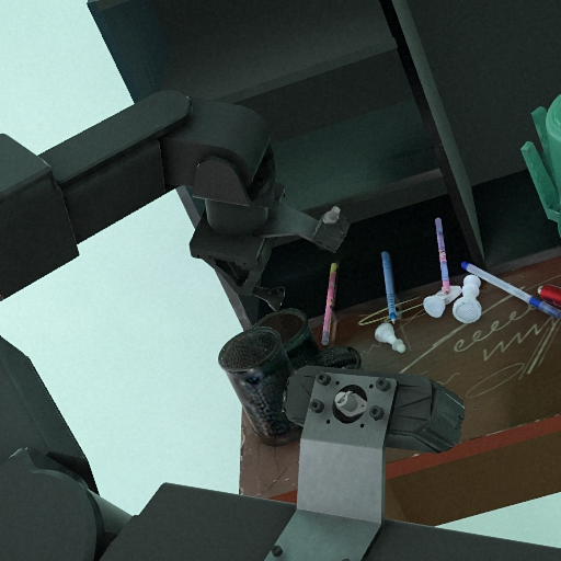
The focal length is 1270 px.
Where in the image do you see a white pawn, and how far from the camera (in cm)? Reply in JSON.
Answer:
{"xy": [385, 332], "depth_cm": 129.6}

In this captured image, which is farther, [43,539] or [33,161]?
[33,161]

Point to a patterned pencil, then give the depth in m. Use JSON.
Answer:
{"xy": [444, 256], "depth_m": 1.362}

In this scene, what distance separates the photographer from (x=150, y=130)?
109.1cm

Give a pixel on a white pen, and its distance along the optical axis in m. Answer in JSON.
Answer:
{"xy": [527, 298], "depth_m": 1.261}

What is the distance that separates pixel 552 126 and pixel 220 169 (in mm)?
308

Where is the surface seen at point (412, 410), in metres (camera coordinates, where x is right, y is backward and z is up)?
(0.066, -0.638, -0.065)

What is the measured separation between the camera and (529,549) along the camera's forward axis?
0.591 metres

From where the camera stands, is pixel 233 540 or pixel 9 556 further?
pixel 9 556

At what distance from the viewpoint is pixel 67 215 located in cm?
105.0

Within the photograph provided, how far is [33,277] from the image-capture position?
105.6 cm

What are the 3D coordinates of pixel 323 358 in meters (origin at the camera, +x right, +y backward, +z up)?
(0.043, -1.276, -0.079)

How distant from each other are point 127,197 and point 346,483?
0.518 m

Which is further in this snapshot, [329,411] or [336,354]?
[336,354]

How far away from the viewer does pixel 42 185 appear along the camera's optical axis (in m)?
1.019

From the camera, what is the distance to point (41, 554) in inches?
28.56

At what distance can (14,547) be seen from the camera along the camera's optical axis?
739 millimetres

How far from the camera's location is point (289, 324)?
51.53 inches

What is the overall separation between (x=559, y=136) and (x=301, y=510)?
594 millimetres

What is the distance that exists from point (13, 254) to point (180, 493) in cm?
38.0
